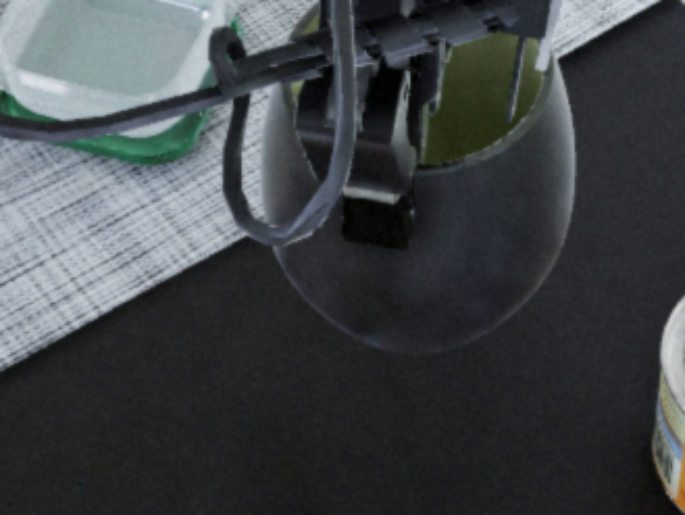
Report the point-to-point distance between point (x=80, y=491) and point (x=78, y=126).
a) 441 mm
b) 308 mm
Answer:
b) 308 mm
how far is point (x=121, y=388) from point (x=611, y=395) in real life
a) 185 mm
b) 399 mm
c) 863 mm
Answer:
a) 185 mm
Find out if point (x=65, y=361) is farther than 2100 mm from the camera
a) No
b) Yes
Answer:
a) No
